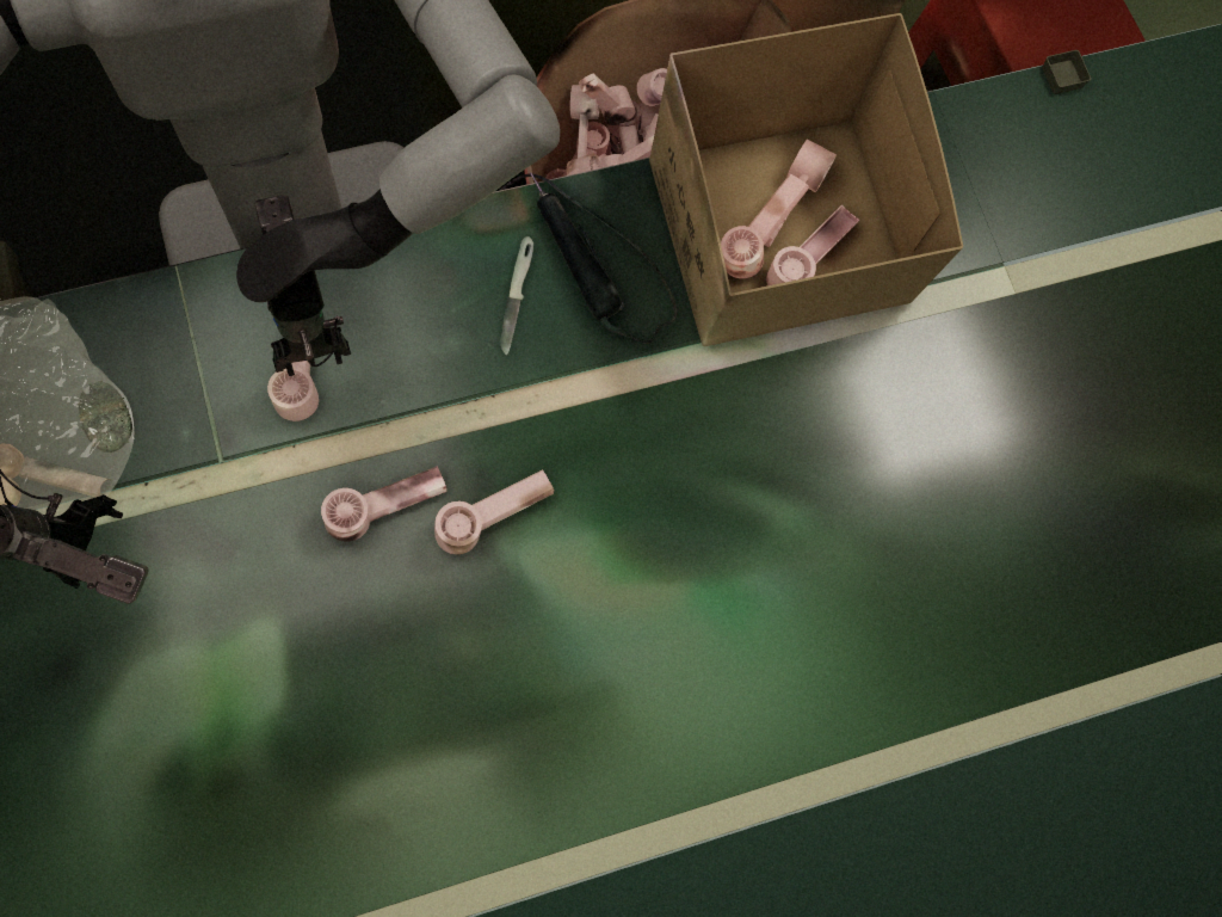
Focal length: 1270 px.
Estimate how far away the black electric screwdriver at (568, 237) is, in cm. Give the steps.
Actual size: about 21.1 cm
Opposite edges: (543, 191), (612, 315)
Apparent size = sqrt((612 - 543)^2 + (315 - 191)^2) = 142 px
Distance from the camera = focal length * actual size / apparent size = 1270 * 21.1 / 142 = 188.7 cm
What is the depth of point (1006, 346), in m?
1.858
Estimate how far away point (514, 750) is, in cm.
164.2
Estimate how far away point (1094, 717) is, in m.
1.713
